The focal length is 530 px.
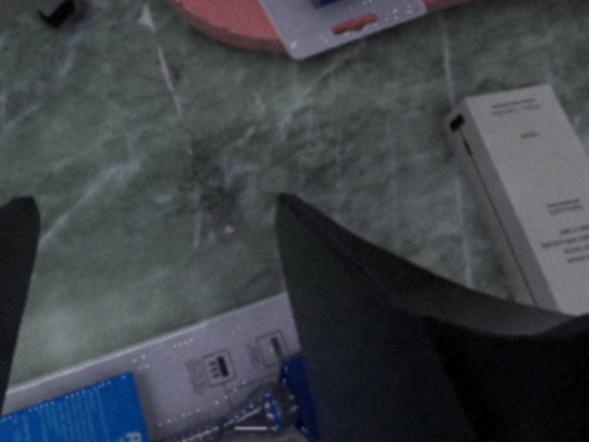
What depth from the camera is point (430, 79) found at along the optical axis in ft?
1.22

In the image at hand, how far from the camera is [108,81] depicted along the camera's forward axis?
32.5cm

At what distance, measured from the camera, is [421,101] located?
366 millimetres

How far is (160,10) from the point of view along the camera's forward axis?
1.135ft

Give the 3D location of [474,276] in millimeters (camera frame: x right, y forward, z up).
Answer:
(97, 341, -26)

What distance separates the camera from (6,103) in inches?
12.12

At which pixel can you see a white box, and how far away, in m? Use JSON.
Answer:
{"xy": [533, 221], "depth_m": 0.318}

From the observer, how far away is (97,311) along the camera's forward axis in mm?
292

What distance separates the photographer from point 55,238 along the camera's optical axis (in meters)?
0.30

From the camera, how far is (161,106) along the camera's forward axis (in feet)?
1.08
